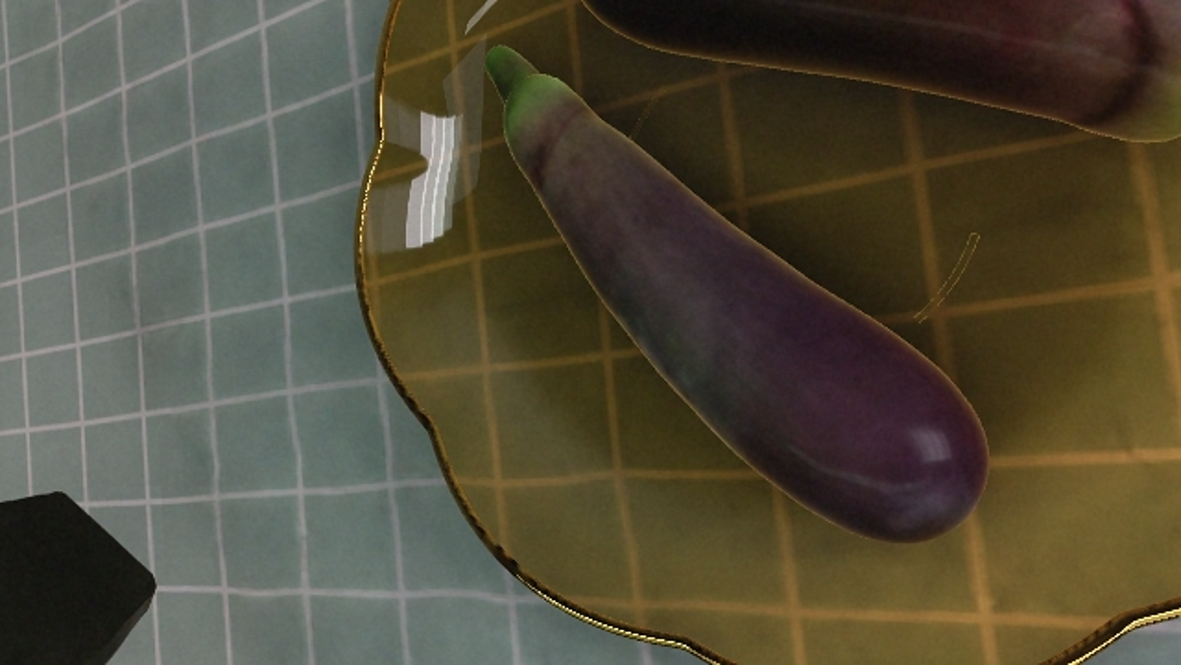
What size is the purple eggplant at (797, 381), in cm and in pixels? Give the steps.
Physical size ~ 13.4 cm
Edges: (522, 173), (972, 513)
Size in pixels = sqrt((972 - 522)**2 + (513 - 173)**2) = 564 px
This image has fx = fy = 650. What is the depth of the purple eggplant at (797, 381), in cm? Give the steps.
Distance from the camera = focal length * physical size / size in pixels = 650 * 13.4 / 564 = 15.4 cm
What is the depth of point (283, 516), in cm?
26.6
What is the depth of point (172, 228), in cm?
29.6
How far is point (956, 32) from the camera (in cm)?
14.0
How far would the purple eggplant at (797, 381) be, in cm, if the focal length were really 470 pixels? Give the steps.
Distance from the camera = focal length * physical size / size in pixels = 470 * 13.4 / 564 = 11.2 cm
